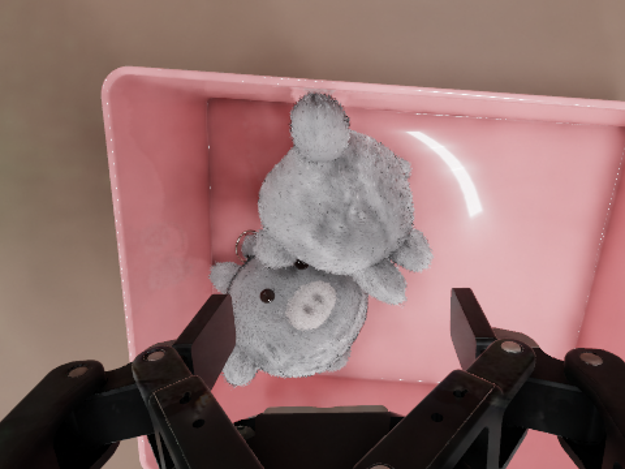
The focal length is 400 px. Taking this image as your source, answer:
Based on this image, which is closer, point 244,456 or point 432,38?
point 244,456

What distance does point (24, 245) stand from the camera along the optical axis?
343 mm

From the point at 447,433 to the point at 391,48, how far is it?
0.25 metres

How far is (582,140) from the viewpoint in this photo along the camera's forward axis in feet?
0.85

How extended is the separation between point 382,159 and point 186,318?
0.18 meters

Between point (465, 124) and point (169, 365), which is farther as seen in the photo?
point (465, 124)

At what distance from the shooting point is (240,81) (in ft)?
0.61

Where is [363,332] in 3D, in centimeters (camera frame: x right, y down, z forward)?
(4.3, 8.0, 32.6)

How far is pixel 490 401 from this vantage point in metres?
0.08

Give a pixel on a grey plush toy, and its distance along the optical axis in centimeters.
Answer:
(357, 228), 21.7 centimeters

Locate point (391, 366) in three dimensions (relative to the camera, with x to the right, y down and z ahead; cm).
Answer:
(6.7, 11.2, 33.5)

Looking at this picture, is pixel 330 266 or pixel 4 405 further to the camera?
pixel 4 405

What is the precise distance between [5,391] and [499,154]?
467 millimetres

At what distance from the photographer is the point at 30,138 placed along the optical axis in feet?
1.03

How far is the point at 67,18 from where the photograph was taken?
0.28 meters

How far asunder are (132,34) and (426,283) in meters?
0.28

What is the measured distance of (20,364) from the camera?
1.248ft

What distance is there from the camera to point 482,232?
0.29 m
